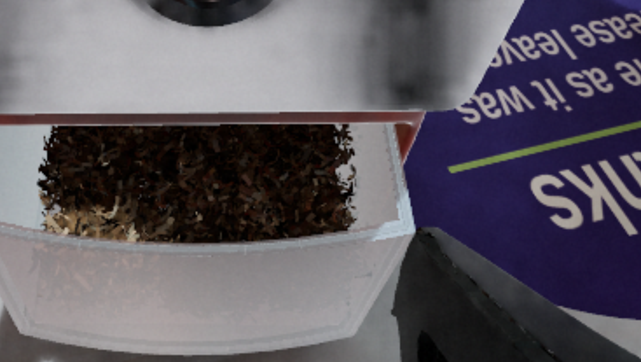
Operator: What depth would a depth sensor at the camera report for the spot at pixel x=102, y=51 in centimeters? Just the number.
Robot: 6.2
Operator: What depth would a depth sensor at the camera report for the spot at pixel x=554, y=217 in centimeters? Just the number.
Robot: 15.2
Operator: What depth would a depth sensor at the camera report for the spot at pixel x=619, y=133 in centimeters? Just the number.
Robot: 16.6
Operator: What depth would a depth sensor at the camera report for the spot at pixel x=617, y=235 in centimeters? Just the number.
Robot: 15.2
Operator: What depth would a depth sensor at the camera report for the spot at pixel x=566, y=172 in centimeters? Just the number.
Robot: 15.9
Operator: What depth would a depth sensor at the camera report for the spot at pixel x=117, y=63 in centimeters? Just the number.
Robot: 6.3
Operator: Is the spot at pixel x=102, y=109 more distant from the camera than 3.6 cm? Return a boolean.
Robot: true
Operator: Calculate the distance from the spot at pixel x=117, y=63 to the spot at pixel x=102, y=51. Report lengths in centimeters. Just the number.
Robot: 0.2
